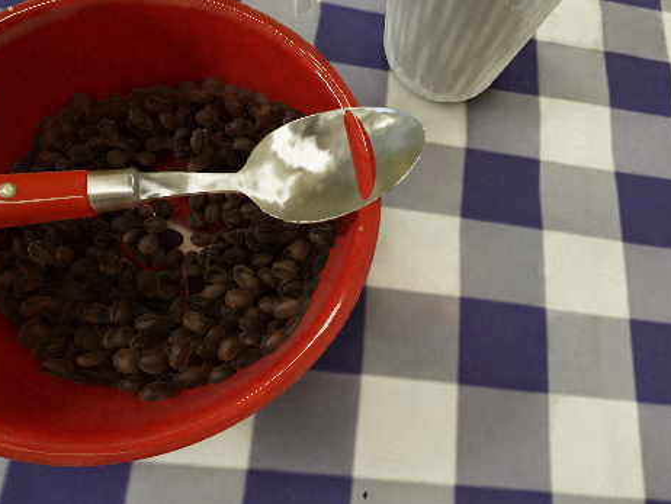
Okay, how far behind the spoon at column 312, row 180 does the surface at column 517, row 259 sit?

48 millimetres

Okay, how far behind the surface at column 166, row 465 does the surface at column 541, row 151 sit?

49 millimetres

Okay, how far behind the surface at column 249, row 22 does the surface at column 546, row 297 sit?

37 millimetres

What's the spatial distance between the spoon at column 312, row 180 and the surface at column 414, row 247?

70 millimetres

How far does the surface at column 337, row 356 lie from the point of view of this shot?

167 millimetres

